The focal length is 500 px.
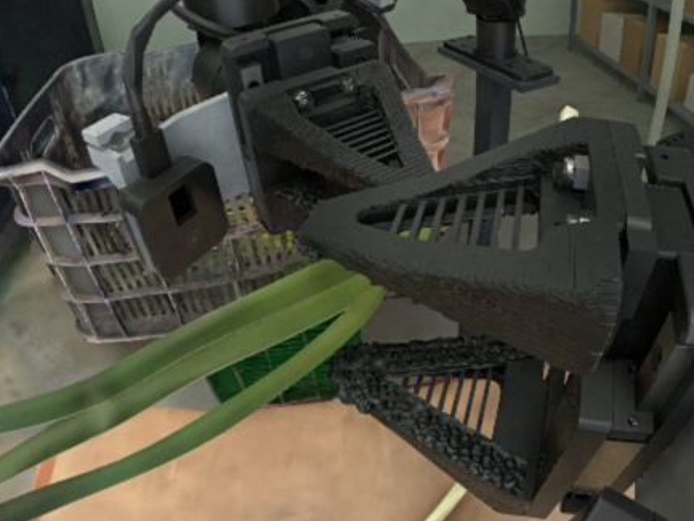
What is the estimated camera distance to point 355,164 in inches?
6.75

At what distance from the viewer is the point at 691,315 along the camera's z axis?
0.072 metres

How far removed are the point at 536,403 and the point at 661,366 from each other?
0.074 metres

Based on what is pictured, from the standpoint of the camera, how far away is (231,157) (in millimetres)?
232

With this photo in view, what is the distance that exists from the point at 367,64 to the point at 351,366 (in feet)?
0.411

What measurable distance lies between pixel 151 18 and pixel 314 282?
0.120 m

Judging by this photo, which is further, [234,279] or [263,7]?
[234,279]

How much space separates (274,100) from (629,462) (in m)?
0.172

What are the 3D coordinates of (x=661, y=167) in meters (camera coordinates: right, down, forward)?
(0.076, -0.020, 0.102)

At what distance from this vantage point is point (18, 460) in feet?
0.312

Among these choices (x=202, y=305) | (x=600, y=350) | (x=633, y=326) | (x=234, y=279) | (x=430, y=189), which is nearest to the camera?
(x=600, y=350)

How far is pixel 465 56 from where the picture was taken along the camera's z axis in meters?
0.713

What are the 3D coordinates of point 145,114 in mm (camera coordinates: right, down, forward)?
(-78, -55, 174)

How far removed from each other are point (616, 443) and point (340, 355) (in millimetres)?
100

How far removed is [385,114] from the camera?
0.618ft

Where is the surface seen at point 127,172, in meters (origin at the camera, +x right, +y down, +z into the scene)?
(-0.093, -0.035, 0.193)

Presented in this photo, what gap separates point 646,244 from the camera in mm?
80

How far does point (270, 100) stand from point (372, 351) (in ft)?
0.340

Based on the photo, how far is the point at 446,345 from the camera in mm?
175

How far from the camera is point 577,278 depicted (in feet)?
0.255

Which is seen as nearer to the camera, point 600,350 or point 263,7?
point 600,350

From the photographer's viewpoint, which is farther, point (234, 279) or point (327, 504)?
point (234, 279)

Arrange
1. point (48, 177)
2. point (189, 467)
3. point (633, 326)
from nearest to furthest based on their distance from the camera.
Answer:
point (633, 326)
point (189, 467)
point (48, 177)
